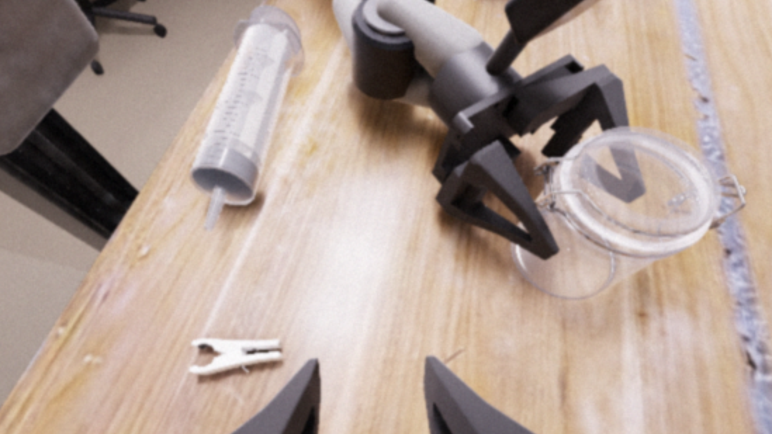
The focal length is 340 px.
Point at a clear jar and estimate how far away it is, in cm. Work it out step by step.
Position in the image: (606, 195)
Edges: (587, 139), (651, 262)
Size in the image = sqrt((651 - 587)^2 + (262 - 139)^2) = 139 px
True size: about 7.6 cm
Depth = focal length * true size / size in the image = 340 * 7.6 / 139 = 18.6 cm
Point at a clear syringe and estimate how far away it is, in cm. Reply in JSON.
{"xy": [262, 68], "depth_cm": 28.1}
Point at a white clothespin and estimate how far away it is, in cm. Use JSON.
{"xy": [229, 350], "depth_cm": 22.2}
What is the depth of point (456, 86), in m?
0.233
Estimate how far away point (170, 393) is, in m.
0.224
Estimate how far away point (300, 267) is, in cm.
25.9
